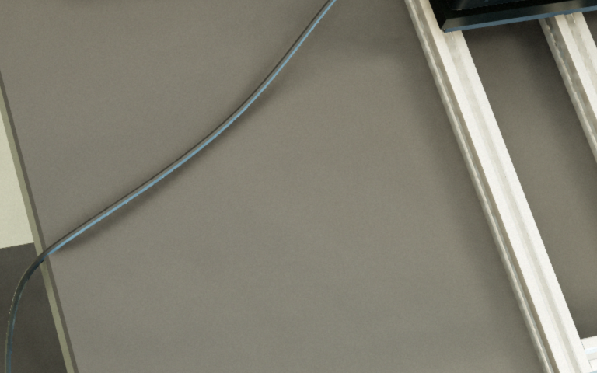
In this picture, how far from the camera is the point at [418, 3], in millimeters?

Looks like 1008 mm.

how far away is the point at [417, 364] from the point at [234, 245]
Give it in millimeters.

Just about 122 mm.

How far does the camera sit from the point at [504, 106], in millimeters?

I'd say 1010 mm.

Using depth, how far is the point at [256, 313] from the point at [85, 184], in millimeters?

Close to 120 mm.

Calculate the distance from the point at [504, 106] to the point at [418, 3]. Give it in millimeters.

That's roughly 82 mm.

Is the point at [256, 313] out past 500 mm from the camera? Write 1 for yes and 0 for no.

1

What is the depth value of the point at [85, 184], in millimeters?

About 918 mm from the camera.

